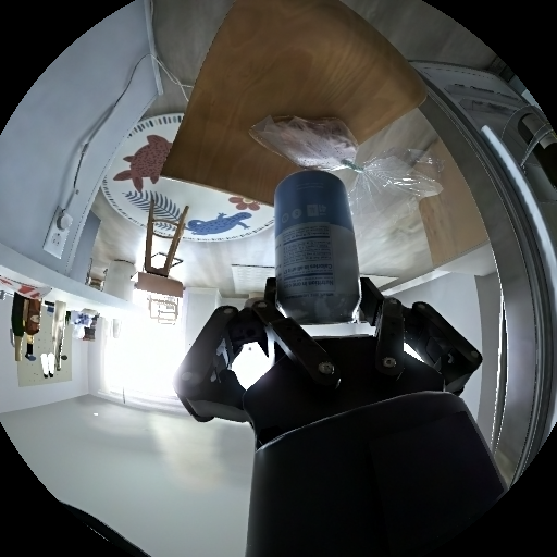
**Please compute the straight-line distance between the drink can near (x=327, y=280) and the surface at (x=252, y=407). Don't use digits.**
ninety millimetres

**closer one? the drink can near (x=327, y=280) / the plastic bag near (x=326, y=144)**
the drink can

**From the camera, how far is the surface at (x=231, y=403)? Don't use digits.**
sixty-eight millimetres

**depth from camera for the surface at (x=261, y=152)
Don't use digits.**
four hundred eight millimetres

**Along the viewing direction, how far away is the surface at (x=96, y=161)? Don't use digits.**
four hundred four millimetres

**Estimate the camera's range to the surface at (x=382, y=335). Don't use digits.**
eighty-five millimetres

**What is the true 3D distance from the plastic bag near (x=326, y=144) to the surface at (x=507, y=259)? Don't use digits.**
four hundred seven millimetres

